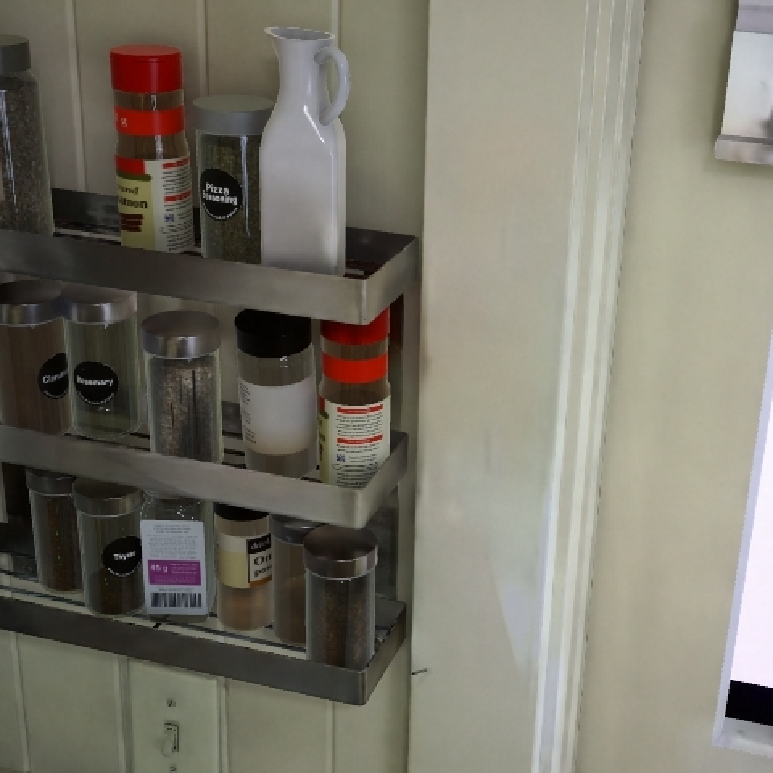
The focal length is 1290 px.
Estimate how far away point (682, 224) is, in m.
0.83
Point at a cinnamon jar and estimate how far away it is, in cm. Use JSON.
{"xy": [41, 342], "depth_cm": 76.7}
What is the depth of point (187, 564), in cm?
82.2
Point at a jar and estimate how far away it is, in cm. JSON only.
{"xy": [186, 543], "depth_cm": 81.6}
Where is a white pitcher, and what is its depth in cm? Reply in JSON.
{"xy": [301, 158], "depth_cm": 66.8}
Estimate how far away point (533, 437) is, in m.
0.76
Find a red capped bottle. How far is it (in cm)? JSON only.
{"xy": [160, 89], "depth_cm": 71.3}
